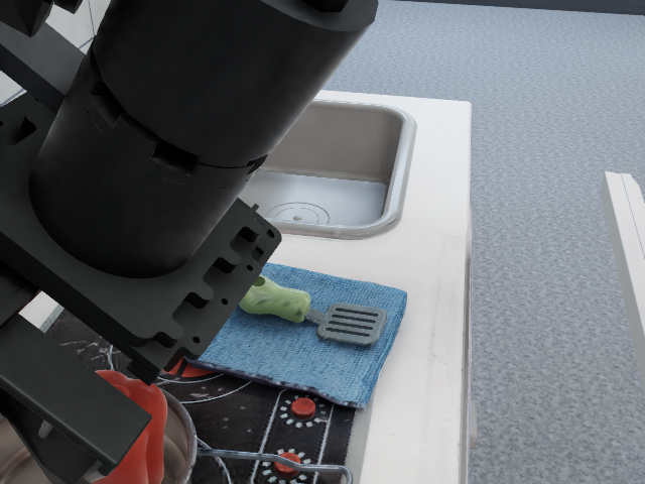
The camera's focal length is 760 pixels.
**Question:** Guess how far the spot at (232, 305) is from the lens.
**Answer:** 25.2 centimeters.

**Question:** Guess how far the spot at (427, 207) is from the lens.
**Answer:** 56.9 centimeters.

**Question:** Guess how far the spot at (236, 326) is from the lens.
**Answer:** 42.7 centimeters.

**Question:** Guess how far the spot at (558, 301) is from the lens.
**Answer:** 154.5 centimeters.

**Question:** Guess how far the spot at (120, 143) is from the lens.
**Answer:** 19.2 centimeters.

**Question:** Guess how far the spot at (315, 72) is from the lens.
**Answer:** 18.0 centimeters.

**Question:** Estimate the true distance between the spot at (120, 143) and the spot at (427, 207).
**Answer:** 39.9 centimeters.

